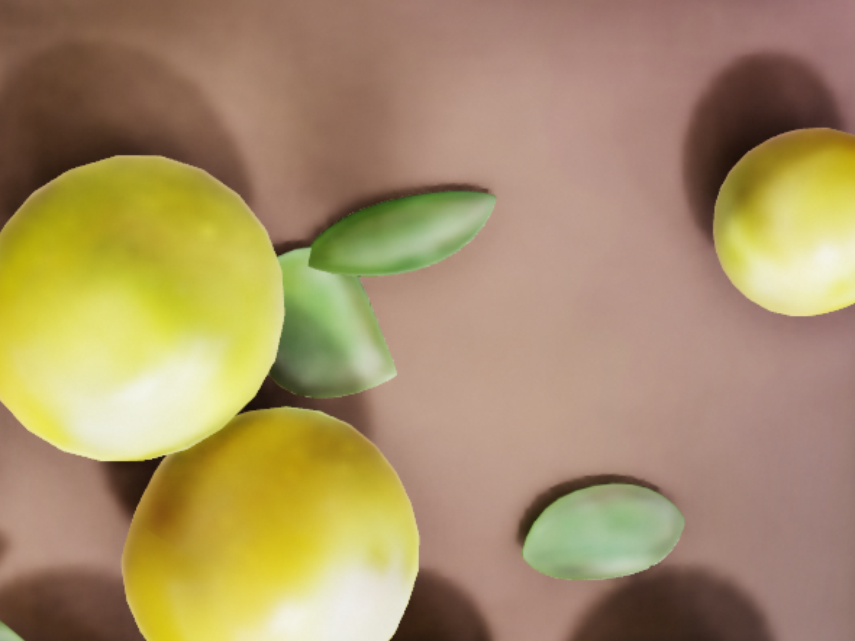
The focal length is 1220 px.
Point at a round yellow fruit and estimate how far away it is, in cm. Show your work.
Position in the image: (251, 514)
Opposite edges: (142, 633), (401, 483)
Apparent size = sqrt((401 - 142)^2 + (633 - 483)^2) = 299 px
Physical size ≈ 4.3 cm
Distance from the camera = focal length * physical size / apparent size = 1220 * 4.3 / 299 = 17.5 cm
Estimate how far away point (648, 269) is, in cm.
20.0
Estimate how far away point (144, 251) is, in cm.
15.7
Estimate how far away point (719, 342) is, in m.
0.204
